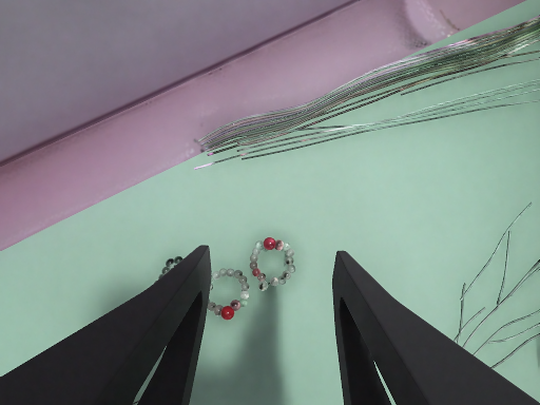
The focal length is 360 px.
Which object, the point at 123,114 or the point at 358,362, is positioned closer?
the point at 358,362

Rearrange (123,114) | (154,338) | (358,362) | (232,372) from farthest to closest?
(123,114), (232,372), (358,362), (154,338)

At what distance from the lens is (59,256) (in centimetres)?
19.7

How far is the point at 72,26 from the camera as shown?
0.462ft

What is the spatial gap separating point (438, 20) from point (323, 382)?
0.713 ft

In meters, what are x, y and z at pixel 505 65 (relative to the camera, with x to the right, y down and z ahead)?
(0.137, -0.079, 0.208)

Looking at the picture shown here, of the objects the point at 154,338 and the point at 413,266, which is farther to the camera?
the point at 413,266

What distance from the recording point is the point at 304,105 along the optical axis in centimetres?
20.4

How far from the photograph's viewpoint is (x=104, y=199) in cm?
20.1

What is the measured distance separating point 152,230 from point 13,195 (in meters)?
0.082

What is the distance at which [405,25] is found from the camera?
0.215 m

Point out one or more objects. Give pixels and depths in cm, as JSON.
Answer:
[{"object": "beaded ring", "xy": [263, 245], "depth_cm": 19.1}]

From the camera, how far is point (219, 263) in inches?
7.68

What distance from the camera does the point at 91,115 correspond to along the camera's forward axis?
199 millimetres

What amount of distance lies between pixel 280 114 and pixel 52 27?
113mm

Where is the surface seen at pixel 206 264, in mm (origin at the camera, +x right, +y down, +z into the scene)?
(-20, 19, 112)

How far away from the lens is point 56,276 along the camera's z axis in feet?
0.640

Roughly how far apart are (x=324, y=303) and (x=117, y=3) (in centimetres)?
16.7
